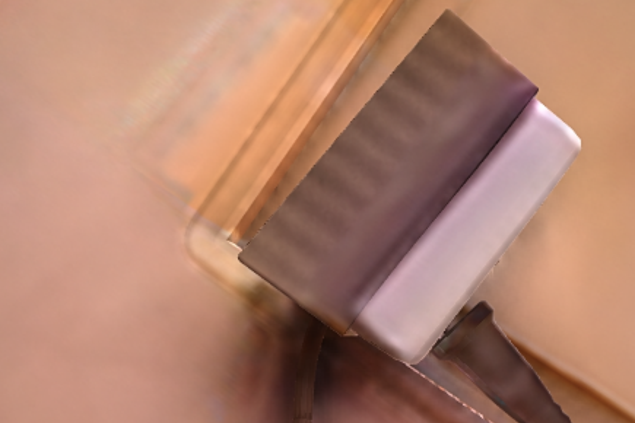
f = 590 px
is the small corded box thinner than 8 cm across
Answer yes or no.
yes
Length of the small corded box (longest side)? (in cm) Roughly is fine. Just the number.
8
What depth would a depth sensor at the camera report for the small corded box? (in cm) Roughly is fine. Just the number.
15
